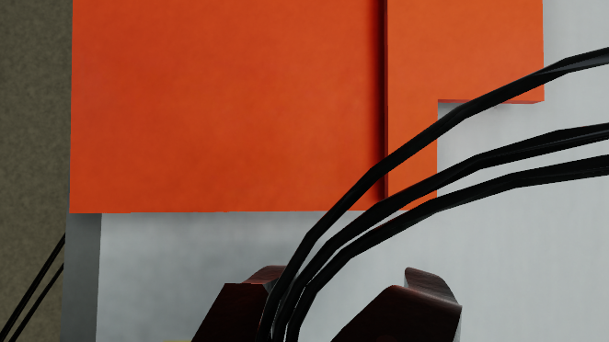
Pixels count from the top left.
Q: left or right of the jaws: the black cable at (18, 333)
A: left
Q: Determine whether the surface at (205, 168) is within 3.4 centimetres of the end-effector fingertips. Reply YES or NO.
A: NO.
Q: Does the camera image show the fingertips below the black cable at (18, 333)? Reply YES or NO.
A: NO.
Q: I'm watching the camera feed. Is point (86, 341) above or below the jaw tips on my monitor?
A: Below.
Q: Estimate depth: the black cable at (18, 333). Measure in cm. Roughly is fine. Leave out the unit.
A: 27
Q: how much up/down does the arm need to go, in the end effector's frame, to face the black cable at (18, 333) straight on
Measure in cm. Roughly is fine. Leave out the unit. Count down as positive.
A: +14
